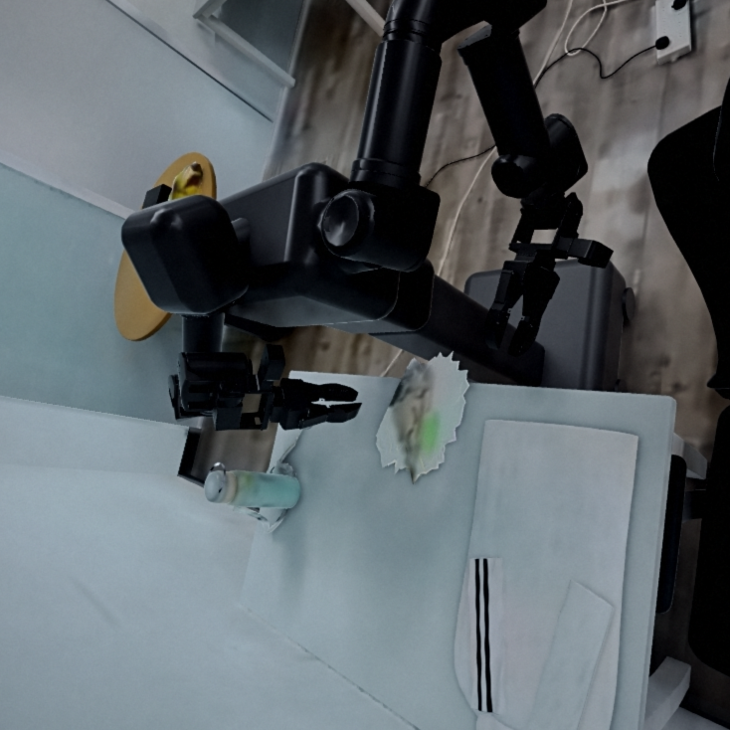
Tell me the distance from the camera to the white cloth at <566, 691>. Use a full sentence.
Answer: The range from the camera to the white cloth at <566, 691> is 66.9 cm.
Tell me how far into the scene the white power strip at <677, 34> sits, measured from the camera. Use a full sentence.
Answer: In camera coordinates, the white power strip at <677, 34> has a depth of 156.1 cm.
quick q: the water bottle at <247, 491> under 50 cm from the cam? True or false?
Answer: false
